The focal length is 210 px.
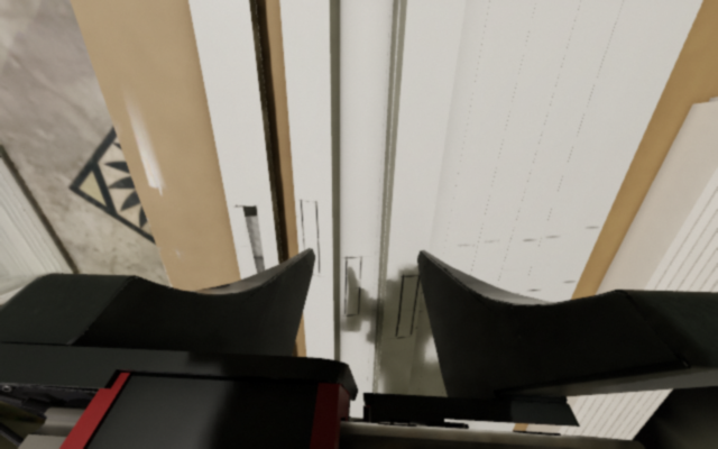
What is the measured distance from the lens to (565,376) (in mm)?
42

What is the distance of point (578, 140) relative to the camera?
0.228 meters

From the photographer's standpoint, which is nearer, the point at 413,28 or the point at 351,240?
the point at 413,28

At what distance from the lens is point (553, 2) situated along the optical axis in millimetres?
182

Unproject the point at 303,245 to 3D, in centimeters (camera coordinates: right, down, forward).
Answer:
(-6.0, 2.2, 22.9)

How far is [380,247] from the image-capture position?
9.39 inches

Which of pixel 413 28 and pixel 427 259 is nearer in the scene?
pixel 427 259

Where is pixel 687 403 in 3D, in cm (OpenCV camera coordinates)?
(124.4, 67.8, 81.0)

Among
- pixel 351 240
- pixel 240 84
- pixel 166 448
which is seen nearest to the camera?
pixel 166 448

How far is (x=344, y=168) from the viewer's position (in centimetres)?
20.9

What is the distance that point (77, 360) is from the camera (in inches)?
1.13

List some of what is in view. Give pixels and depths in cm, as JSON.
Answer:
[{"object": "white slat", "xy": [466, 218], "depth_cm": 24.4}]

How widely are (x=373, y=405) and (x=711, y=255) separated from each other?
20.10 inches

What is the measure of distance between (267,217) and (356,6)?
19.3 centimetres

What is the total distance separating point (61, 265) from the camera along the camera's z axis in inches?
39.79

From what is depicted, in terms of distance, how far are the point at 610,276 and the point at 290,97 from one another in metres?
0.497

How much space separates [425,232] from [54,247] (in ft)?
5.505

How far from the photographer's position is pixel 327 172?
0.632 feet
